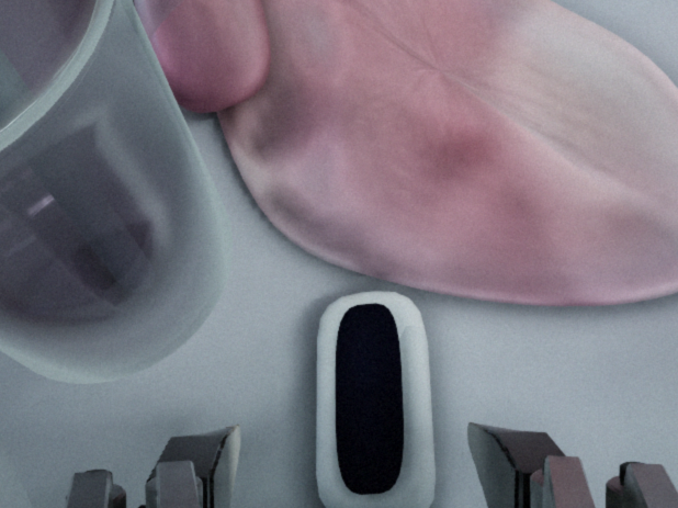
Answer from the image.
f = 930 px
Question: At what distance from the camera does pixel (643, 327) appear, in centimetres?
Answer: It's roughly 25.5cm from the lens.

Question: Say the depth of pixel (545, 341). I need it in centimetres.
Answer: Estimated at 25.8cm.

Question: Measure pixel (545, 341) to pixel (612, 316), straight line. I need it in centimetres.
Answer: Around 2.0cm, point to point.

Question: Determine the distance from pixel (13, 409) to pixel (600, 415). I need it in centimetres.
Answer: I'd say 17.2cm.

